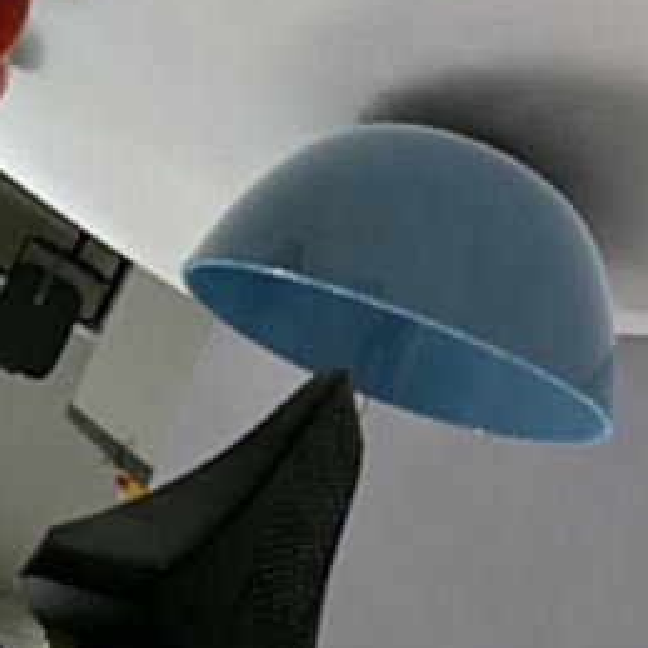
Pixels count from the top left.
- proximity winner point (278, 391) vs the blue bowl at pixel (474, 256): The blue bowl at pixel (474, 256)
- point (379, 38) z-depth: 218 millimeters
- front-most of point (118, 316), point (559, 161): Point (559, 161)
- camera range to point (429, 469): 476 millimeters
